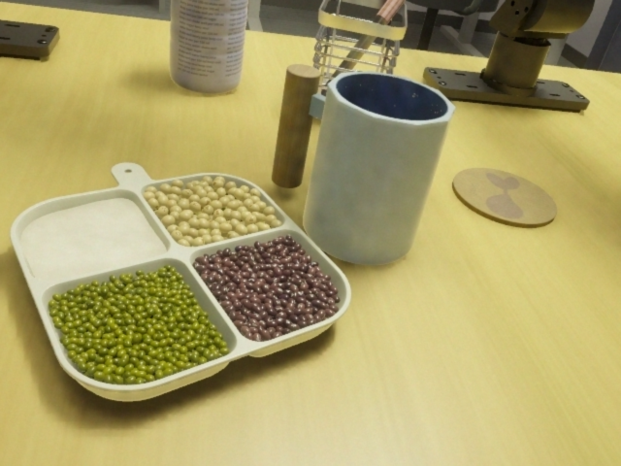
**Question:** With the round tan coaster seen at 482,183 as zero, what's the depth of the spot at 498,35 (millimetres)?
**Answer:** 171 millimeters

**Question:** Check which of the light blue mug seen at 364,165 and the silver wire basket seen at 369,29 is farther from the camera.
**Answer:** The silver wire basket

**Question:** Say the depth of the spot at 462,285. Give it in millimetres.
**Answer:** 396 millimeters

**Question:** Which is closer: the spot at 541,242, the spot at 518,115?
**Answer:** The spot at 541,242

